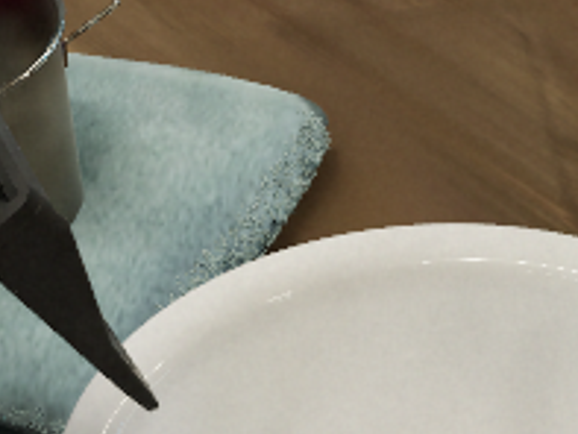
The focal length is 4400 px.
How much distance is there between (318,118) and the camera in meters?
1.352

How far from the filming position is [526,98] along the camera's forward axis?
1.383m

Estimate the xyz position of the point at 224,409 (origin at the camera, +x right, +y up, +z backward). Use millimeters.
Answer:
(-18, -53, -1206)

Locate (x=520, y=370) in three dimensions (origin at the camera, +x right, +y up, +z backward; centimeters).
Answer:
(6.4, -4.3, -122.5)

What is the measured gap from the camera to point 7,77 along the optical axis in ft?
4.358

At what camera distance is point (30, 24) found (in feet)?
4.287

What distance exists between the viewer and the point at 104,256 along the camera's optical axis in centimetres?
128.3

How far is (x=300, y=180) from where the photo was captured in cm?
133.3

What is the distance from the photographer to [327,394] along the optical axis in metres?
1.224

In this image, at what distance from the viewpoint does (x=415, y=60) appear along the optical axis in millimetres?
1400

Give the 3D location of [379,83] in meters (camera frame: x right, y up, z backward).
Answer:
(0.029, 0.042, -1.391)

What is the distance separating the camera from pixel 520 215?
133.8 cm
